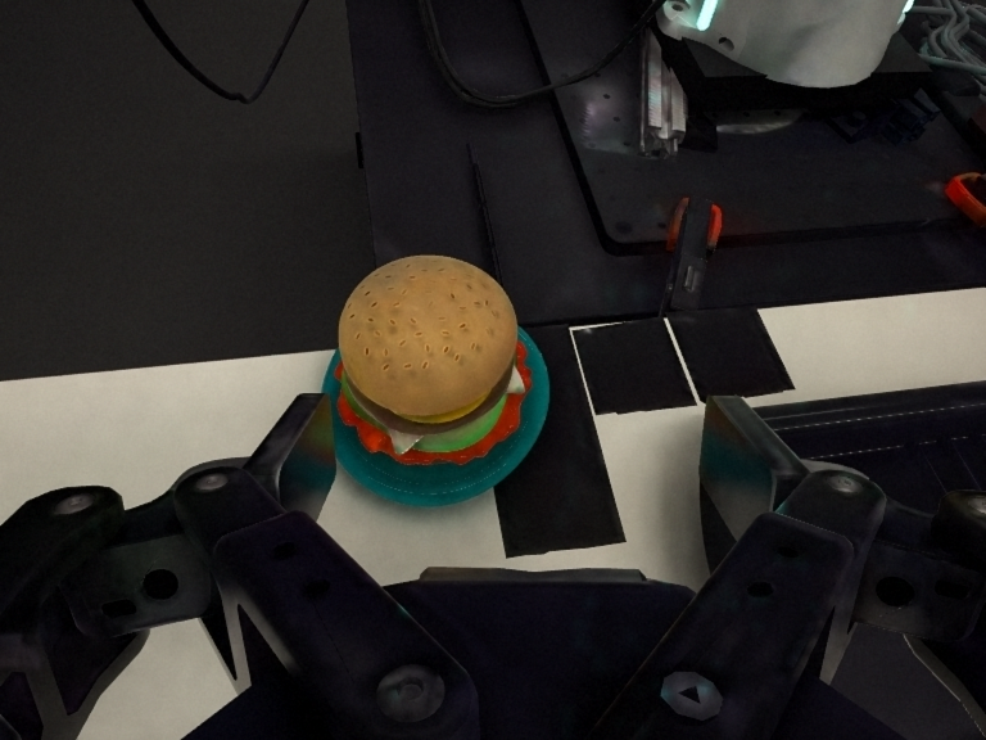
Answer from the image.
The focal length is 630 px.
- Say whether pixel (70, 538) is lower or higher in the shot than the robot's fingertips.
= Lower
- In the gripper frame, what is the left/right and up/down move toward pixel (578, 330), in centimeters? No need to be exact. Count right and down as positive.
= 4, 3
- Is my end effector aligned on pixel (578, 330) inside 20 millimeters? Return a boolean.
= False
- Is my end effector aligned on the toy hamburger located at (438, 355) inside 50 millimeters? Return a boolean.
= True
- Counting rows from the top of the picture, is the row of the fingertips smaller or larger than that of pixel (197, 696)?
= Smaller
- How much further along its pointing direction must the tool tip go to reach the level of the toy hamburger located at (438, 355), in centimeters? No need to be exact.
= 6
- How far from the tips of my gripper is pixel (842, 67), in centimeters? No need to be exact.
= 39
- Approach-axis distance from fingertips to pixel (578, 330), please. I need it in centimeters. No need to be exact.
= 15
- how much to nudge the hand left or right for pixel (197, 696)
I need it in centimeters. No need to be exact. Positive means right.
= -11
